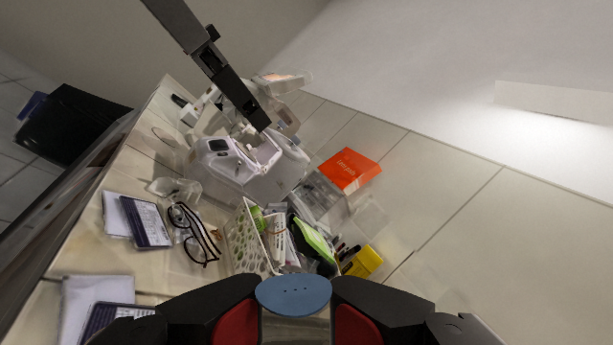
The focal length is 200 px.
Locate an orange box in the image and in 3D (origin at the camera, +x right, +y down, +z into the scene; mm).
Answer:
[351,167], at (159, -19, 725)

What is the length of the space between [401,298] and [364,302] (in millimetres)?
22

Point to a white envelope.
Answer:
(70, 310)

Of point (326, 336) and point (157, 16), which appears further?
point (326, 336)

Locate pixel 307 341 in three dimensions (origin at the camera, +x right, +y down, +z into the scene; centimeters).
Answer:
(0.3, 31.8, 38.2)

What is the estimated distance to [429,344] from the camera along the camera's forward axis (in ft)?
0.29

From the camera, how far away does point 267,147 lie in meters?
0.61

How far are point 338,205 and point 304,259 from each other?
320 millimetres

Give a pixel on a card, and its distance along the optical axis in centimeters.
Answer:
(147, 217), 28.8 centimeters

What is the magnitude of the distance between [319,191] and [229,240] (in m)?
0.40

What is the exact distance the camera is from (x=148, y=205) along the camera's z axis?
0.31 metres

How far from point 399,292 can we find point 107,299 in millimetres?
246

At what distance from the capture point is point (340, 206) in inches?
26.56

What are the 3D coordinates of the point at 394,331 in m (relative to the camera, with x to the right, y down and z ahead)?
(0.040, 0.072, 0.093)

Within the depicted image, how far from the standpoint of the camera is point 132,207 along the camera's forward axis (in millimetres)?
278

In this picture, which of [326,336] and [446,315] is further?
[326,336]

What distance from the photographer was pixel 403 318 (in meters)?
0.10

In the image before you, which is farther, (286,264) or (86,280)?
(286,264)

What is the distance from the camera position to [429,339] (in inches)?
3.52

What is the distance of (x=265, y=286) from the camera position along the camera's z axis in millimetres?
123
